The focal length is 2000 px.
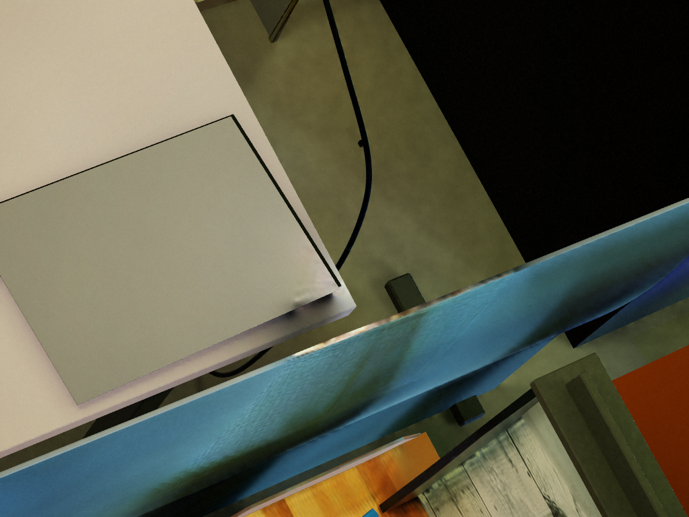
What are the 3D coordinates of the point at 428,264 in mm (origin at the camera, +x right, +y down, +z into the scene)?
(121, 9, 2886)

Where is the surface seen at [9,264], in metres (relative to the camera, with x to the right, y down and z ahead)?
(-0.315, 0.005, 1.881)

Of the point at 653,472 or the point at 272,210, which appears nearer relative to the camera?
the point at 653,472

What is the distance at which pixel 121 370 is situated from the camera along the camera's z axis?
187.7 centimetres

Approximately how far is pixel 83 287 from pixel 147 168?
0.148 m

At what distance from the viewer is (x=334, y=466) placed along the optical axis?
2.709 m

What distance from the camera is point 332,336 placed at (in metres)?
2.786

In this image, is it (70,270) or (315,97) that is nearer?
(70,270)

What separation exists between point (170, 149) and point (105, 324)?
0.666 feet

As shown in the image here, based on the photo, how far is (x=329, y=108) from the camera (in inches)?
115.54

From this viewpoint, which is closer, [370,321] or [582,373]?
[582,373]

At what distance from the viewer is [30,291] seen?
6.160 feet

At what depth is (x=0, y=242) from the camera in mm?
1887

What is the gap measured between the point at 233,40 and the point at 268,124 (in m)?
0.142

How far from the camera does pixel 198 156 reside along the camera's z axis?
1.996m

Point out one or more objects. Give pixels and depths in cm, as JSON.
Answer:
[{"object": "laptop", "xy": [120, 286], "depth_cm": 191.1}]

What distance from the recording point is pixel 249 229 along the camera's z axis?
1982 mm

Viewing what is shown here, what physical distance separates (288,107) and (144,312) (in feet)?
3.425
